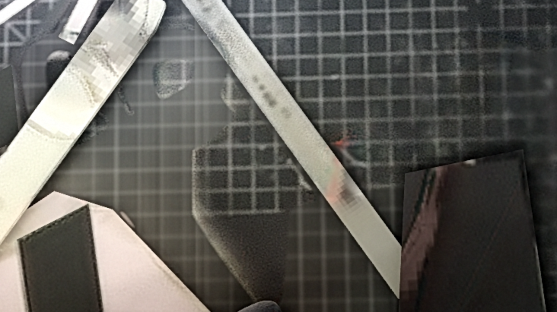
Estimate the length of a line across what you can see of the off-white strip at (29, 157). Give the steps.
Physical size ≈ 2.3 cm
Edges: (10, 144), (52, 174)
Size in the image = sqrt((52 - 10)^2 + (174 - 144)^2) = 52 px
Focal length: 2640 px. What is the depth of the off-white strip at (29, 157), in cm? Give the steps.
Depth = focal length * physical size / size in the image = 2640 * 2.3 / 52 = 116.8 cm
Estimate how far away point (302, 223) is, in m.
1.120
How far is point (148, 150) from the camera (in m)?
1.136
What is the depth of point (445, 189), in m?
1.113
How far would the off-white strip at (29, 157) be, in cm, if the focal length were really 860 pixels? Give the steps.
Depth = focal length * physical size / size in the image = 860 * 2.3 / 52 = 38.0 cm
